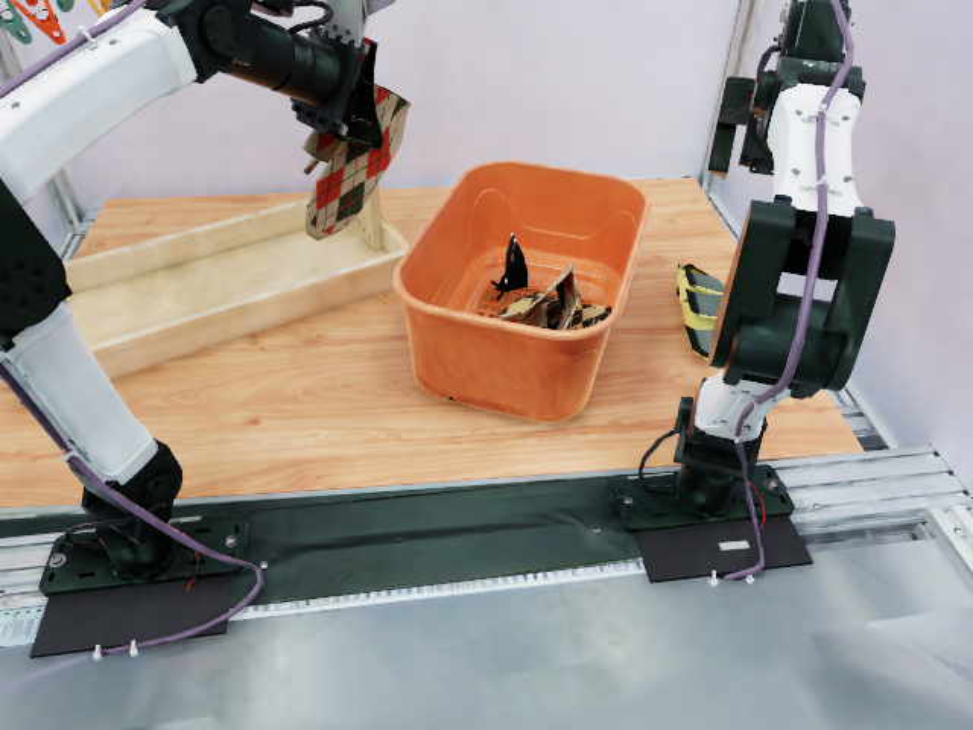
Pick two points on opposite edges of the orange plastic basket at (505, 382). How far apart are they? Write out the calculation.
Actual size: about 28.1 cm
Edge pixels: (406, 252), (621, 314)
Size in the image = sqrt((621 - 406)^2 + (314 - 252)^2) = 224 px
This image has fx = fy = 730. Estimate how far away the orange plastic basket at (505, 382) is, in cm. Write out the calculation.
Depth = focal length * actual size / size in the image = 730 * 28.1 / 224 = 91.6 cm
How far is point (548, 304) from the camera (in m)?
1.044
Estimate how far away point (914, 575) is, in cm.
77.5
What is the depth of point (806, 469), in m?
0.887
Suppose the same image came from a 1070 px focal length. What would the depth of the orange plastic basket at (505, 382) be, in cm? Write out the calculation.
Depth = focal length * actual size / size in the image = 1070 * 28.1 / 224 = 134.2 cm
